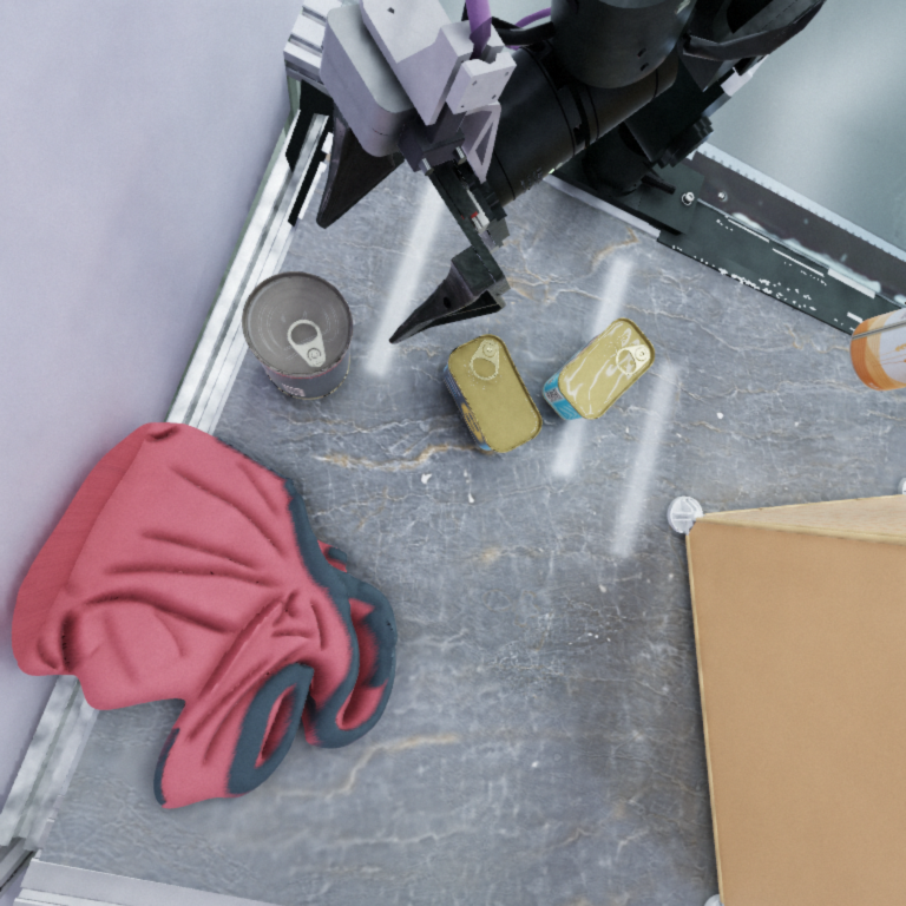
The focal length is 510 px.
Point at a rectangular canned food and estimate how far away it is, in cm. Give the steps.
Position in the image: (614, 347)
Edge pixels: (558, 415), (641, 331)
Size in pixels = sqrt((641 - 558)^2 + (415 - 331)^2) = 118 px
True size: about 10.7 cm
Depth = focal length * true size / size in pixels = 510 * 10.7 / 118 = 46.2 cm
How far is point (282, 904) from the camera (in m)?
0.423
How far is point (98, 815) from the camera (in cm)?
39.8
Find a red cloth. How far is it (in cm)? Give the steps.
Position in the image: (211, 610)
Edge pixels: (75, 495), (334, 747)
Size in pixels = sqrt((334 - 75)^2 + (747 - 495)^2) = 361 px
True size: about 26.8 cm
Depth = focal length * true size / size in pixels = 510 * 26.8 / 361 = 37.9 cm
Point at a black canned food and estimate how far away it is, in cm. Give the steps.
Position in the image: (313, 339)
Edge pixels: (244, 335), (352, 335)
Size in pixels = 352 - 244 = 108 px
True size: about 7.3 cm
Depth = focal length * true size / size in pixels = 510 * 7.3 / 108 = 34.5 cm
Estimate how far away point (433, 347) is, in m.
0.477
